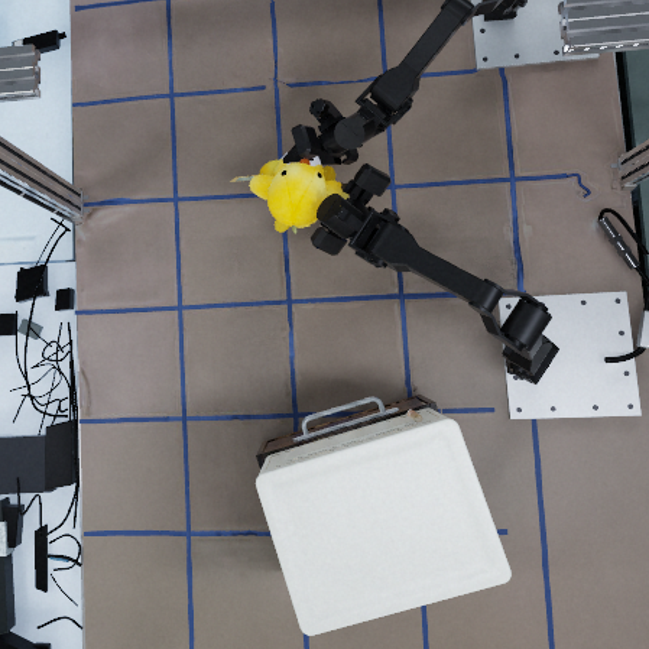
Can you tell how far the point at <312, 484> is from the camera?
4.3 ft or so.

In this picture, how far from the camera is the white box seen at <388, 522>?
4.3 ft from the camera.

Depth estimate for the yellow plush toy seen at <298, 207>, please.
The depth is 4.8 ft.

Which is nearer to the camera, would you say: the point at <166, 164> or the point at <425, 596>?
Pretty sure it's the point at <425, 596>.

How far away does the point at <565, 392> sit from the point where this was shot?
It's 5.7 ft away.

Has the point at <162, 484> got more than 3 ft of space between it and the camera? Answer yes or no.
yes

